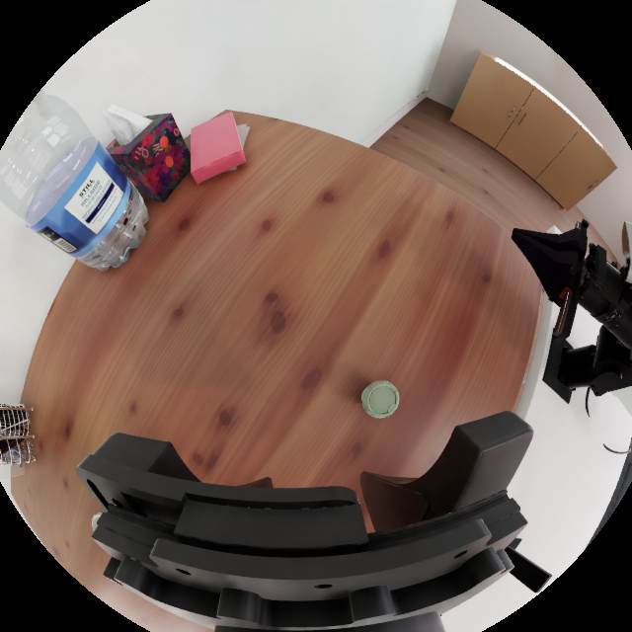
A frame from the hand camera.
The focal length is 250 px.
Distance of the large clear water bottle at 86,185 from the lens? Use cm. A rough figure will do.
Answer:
That's 16 cm.
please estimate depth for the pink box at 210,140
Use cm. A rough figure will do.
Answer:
It's about 31 cm away.
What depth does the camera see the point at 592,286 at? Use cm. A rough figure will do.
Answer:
The camera is 12 cm from the point at 592,286.
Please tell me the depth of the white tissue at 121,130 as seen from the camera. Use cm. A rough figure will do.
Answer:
Estimated at 20 cm.
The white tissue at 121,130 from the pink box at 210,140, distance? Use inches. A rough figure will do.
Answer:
Just about 6 in.
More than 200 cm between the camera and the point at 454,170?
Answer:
No.
